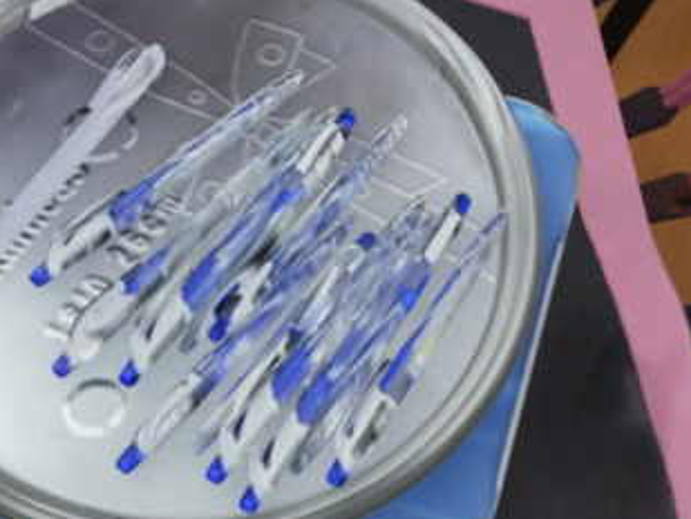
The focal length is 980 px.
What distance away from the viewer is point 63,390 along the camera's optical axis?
1.114 ft

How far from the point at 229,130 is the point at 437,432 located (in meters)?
0.14

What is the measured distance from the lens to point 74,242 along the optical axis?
1.157 ft

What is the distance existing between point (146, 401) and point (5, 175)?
110mm

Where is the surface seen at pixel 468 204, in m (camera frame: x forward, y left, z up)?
(0.379, -0.047, 0.021)

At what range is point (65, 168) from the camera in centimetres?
37.0

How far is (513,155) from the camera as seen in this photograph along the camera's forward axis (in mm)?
386

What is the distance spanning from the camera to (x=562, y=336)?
0.59 meters

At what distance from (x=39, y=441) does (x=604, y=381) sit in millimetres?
352

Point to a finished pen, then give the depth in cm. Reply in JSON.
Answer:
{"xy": [298, 278], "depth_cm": 35.6}

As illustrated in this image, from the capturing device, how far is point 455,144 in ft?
1.31

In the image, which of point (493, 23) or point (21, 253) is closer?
point (21, 253)

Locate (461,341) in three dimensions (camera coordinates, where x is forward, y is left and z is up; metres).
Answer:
(0.361, -0.042, -0.030)

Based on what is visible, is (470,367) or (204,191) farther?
(204,191)

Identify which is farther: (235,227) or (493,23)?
(493,23)

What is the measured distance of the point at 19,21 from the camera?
16.02 inches

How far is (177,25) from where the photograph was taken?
415 millimetres

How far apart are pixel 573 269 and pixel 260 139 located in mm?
275
